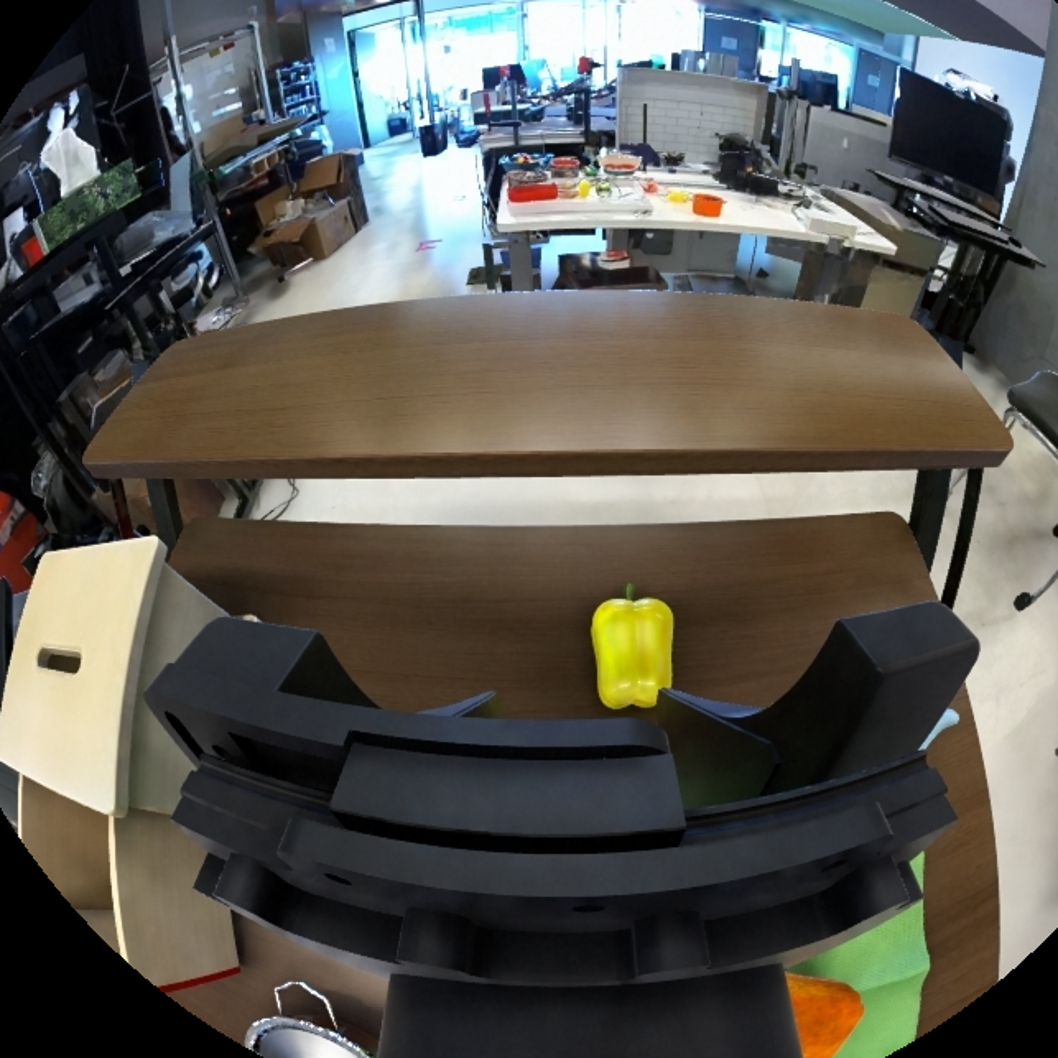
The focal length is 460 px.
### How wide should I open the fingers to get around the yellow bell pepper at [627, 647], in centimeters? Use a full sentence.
The yellow bell pepper at [627, 647] measures 4.0 centimeters across.

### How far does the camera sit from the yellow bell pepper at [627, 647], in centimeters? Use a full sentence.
The yellow bell pepper at [627, 647] sits 21.9 centimeters from the camera.

